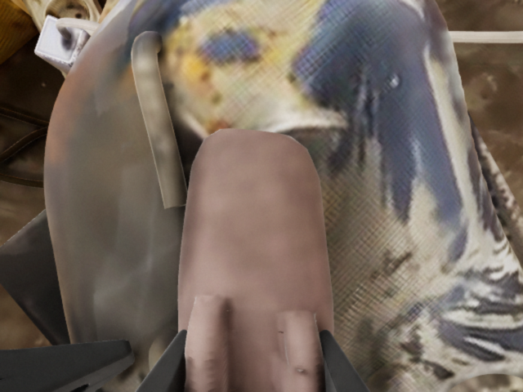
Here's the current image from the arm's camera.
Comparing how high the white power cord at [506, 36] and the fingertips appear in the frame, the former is higher.
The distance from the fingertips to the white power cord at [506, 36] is 26.7 centimetres.
